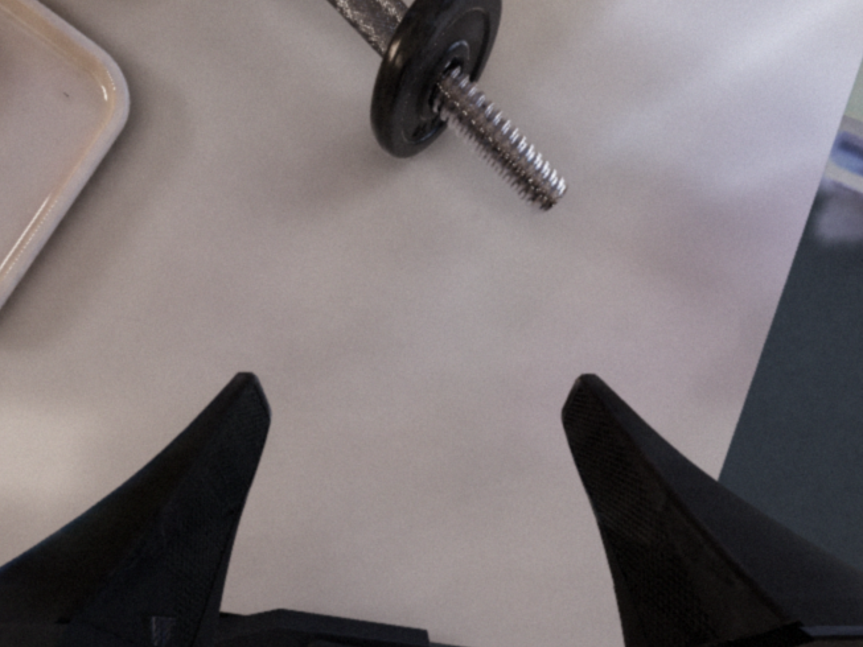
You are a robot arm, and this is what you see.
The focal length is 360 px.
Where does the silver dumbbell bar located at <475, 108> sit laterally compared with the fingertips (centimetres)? 3 centimetres to the right
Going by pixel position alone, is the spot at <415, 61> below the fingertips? No
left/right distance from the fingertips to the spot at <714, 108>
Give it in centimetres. 23 centimetres to the right
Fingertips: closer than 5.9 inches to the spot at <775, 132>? No
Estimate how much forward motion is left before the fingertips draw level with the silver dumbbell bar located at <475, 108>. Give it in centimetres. 15 centimetres
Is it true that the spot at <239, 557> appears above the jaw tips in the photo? No
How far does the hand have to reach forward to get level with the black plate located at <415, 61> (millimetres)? 128 millimetres
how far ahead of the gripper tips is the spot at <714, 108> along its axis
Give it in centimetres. 24 centimetres
